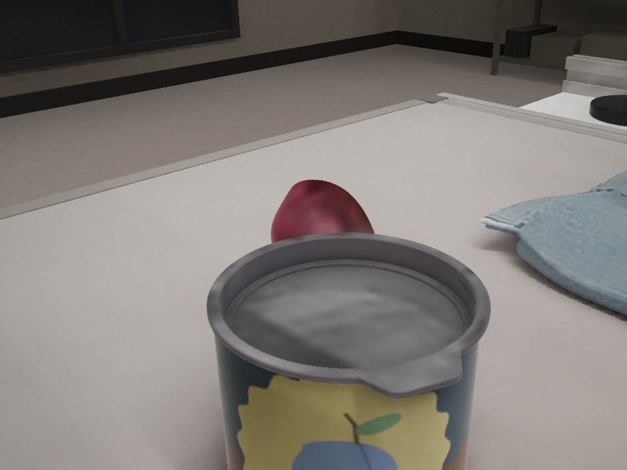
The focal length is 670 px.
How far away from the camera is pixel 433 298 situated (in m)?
0.171

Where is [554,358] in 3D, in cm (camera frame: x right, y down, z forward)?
(8.1, 4.1, 22.5)

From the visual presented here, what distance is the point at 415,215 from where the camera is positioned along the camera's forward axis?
335mm

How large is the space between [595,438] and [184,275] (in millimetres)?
168

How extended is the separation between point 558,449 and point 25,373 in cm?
16.8

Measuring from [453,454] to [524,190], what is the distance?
9.32 inches

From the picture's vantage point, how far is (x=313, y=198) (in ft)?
0.832

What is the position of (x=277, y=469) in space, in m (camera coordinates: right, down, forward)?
(-0.008, 0.051, 0.147)

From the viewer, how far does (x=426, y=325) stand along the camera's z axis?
160mm

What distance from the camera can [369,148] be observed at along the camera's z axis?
0.436 meters

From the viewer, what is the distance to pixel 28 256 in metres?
0.303

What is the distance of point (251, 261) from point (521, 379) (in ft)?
0.328

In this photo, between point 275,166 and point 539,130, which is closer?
point 275,166

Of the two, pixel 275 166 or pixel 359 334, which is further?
pixel 275 166

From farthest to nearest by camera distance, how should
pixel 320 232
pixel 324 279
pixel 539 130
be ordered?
pixel 539 130 → pixel 320 232 → pixel 324 279

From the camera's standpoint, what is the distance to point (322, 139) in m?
0.455

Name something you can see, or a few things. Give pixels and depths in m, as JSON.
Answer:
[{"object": "patterned can", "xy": [294, 325], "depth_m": 0.161}]

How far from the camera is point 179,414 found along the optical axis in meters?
0.204
